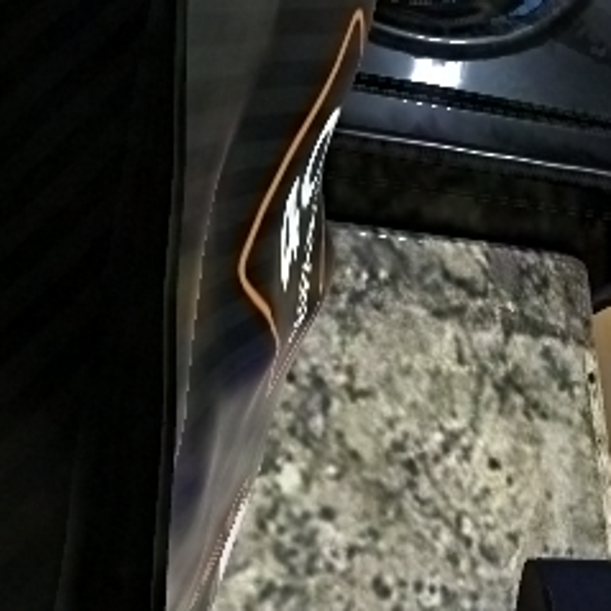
What's the length of the vector from the surface at <471, 262> to the surface at <476, 93>? I need it in inches.
Answer:
2.9
What's the depth to the surface at <476, 93>? I need it in inches.
Answer:
18.0
How far into the scene is the surface at <231, 149>, counting from the camera? I need it in inches.
Answer:
6.6
Can you tell me which is farther away, the surface at <239, 139> or the surface at <440, 435>?
Answer:
surface at <440, 435>
How far away from the viewer does the surface at <471, 262> sit? I need it in inches.
Answer:
19.4
what depth is the surface at <545, 382> at
I need it in inches.
Answer:
19.2
